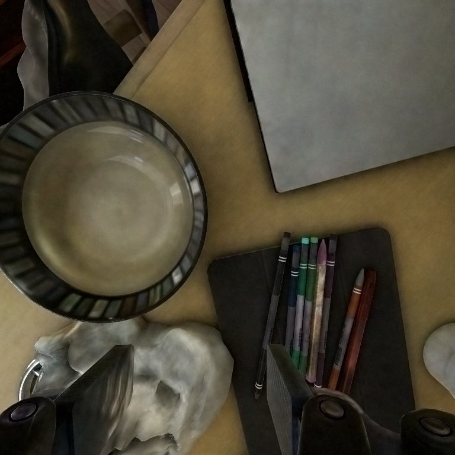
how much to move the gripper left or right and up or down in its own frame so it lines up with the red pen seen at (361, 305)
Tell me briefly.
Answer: Move 5.9 inches to the right and 0.4 inches down.
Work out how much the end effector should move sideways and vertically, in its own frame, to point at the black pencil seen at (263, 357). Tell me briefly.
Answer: You'd move 2.0 inches to the right and 2.7 inches down.
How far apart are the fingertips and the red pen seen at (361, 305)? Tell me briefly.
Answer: approx 8.3 inches
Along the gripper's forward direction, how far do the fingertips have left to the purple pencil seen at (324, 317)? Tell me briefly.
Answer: 6.1 inches or so.
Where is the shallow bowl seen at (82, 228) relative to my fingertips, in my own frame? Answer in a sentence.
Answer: I'd say 5.7 inches to the left, 2.7 inches up and 5.9 inches forward.
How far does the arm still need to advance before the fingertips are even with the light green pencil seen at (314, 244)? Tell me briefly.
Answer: 5.4 inches ahead.
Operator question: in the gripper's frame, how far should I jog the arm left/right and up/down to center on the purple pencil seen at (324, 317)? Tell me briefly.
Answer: It's 4.4 inches to the right and 1.0 inches down.
